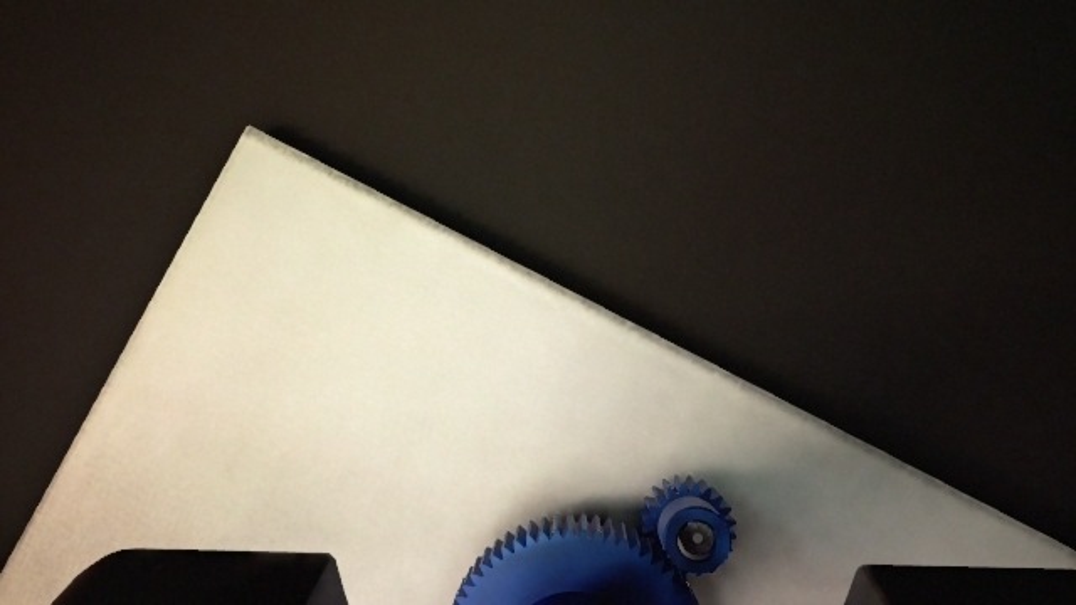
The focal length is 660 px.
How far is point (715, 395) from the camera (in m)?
0.17
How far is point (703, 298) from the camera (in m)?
0.18
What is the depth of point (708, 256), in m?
0.18
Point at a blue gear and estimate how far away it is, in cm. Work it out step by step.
Pixel: (668, 503)
Edges: (652, 490), (727, 559)
Span in pixels = sqrt((727 - 652)**2 + (559 - 490)**2) = 102 px
Physical span ~ 2.3 cm
Distance = focal length * physical span / span in pixels = 660 * 2.3 / 102 = 14.9 cm
